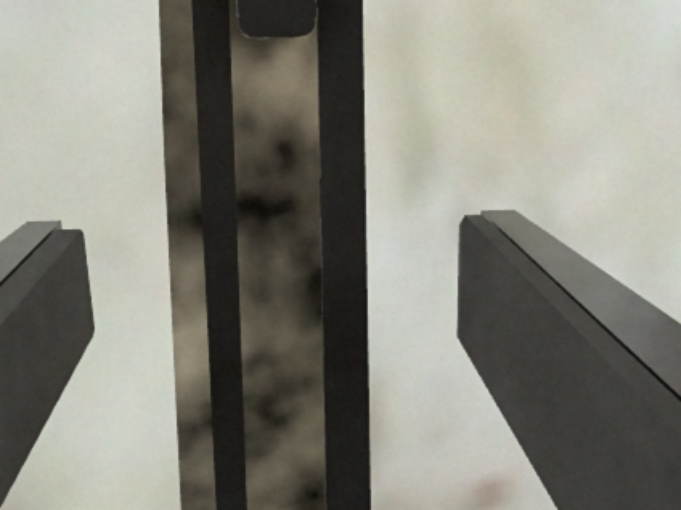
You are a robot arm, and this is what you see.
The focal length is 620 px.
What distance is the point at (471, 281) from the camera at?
2.9 inches
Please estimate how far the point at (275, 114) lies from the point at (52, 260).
1.1 inches
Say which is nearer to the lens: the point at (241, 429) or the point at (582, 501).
the point at (582, 501)
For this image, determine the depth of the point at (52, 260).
2.4 inches
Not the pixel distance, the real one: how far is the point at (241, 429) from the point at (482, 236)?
1.5 inches
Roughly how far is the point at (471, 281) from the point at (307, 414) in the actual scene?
1.1 inches
